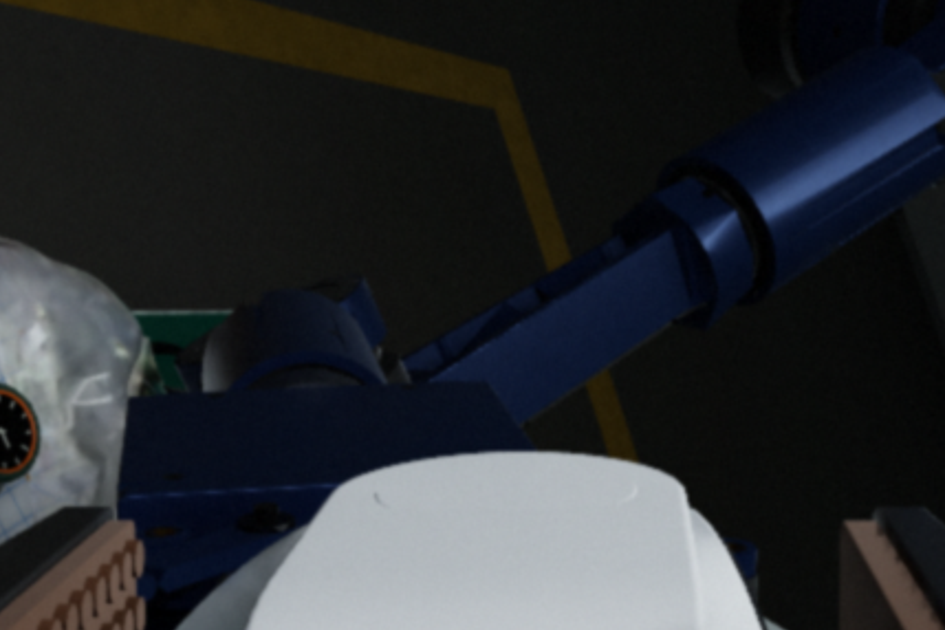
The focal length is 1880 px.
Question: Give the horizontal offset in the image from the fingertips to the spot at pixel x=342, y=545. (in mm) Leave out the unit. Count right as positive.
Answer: -19

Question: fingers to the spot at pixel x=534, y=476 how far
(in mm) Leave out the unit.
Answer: 69

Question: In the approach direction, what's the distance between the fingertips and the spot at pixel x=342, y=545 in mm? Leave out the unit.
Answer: 36

